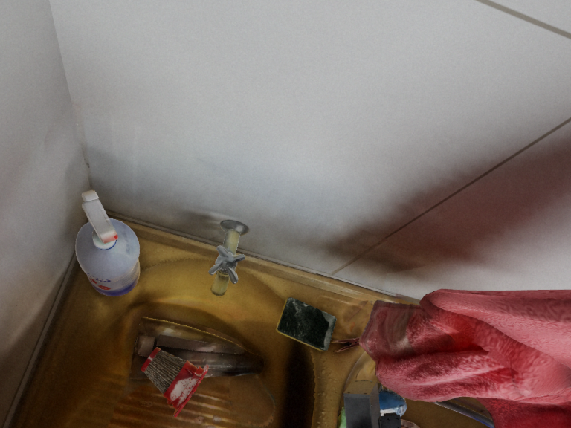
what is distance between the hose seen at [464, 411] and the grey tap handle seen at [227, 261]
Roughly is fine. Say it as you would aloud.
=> sixty-five centimetres
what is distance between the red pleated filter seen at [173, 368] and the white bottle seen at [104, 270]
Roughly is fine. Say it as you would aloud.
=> twenty-seven centimetres
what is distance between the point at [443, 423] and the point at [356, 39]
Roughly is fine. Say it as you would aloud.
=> ninety-four centimetres
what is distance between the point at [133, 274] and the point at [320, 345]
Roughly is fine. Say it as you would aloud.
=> thirty-six centimetres
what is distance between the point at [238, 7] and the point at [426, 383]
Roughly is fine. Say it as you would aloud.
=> forty-six centimetres
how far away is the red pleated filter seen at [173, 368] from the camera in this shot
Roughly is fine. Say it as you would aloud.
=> seventy-five centimetres
